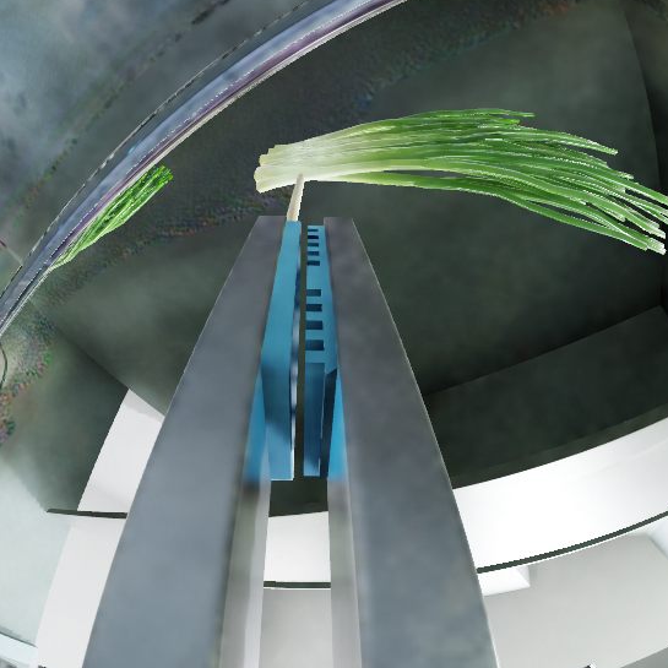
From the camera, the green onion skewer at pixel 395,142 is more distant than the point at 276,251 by 11.5 cm.
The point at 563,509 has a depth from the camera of 40.0 cm.
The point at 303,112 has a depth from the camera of 55.9 cm.
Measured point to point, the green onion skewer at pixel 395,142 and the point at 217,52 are 9.6 cm apart.
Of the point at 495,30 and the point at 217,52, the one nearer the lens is the point at 217,52.
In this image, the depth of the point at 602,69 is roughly 43.8 cm.
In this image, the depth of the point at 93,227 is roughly 23.1 cm.
